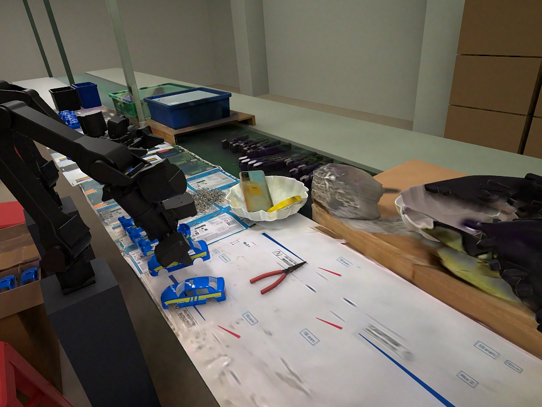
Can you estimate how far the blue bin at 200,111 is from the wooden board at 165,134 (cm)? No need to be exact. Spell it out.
twenty centimetres
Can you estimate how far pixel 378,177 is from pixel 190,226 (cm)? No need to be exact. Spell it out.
fifty-six centimetres
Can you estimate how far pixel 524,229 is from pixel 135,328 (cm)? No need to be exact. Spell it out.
one hundred fifty-seven centimetres
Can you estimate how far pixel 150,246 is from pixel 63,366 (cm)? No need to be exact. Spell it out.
ninety-nine centimetres
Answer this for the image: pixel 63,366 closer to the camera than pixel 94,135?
no
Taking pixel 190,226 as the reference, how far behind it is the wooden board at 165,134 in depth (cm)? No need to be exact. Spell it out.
sixty-seven centimetres
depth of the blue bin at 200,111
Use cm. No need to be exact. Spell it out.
one hundred seventy centimetres
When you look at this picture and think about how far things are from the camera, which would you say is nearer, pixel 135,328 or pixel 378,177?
pixel 378,177
